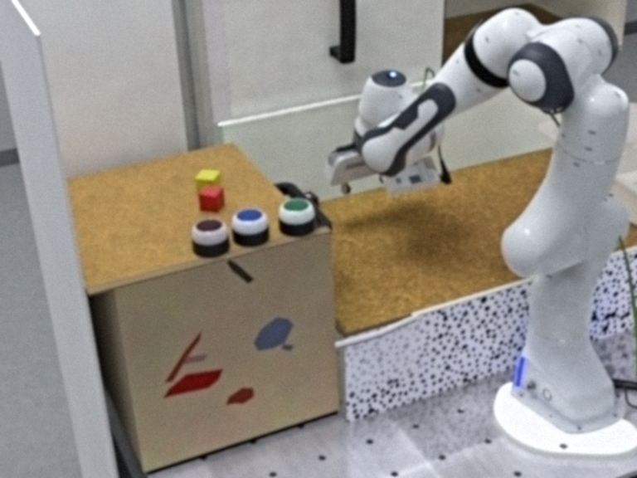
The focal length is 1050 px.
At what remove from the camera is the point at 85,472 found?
7.878ft

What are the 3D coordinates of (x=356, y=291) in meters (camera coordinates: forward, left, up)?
(2.013, -0.072, -0.101)

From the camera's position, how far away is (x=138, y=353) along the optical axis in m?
1.76

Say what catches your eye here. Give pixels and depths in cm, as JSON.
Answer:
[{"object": "button", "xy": [257, 230], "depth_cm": 176.3}, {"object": "red block", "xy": [215, 195], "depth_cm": 186.6}]

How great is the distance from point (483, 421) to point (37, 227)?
37.23 inches

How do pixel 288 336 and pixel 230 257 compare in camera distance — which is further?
pixel 288 336

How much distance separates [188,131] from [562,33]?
79.7 centimetres

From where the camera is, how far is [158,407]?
1823 mm

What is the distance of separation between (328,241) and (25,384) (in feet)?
6.56

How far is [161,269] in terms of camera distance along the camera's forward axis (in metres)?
1.73

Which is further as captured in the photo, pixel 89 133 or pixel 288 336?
pixel 89 133

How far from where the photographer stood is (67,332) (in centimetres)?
203.8

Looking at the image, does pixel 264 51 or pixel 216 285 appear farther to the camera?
pixel 264 51

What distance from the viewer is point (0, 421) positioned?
131.20 inches

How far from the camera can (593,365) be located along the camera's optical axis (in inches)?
76.32

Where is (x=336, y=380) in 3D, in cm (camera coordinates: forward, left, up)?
(196.6, -3.3, -26.4)

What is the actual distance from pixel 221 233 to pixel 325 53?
61.2 cm

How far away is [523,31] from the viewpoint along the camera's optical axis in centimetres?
173.0
